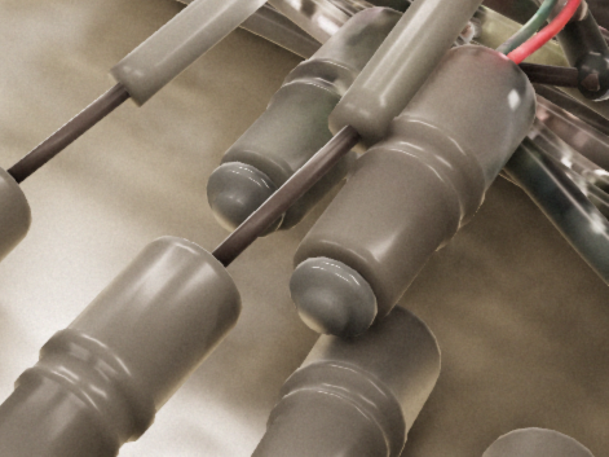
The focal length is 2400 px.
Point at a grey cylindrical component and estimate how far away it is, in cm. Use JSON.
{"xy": [445, 115], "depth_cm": 43.4}
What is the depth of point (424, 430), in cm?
43.3
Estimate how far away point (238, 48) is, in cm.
55.4
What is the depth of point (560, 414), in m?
0.43
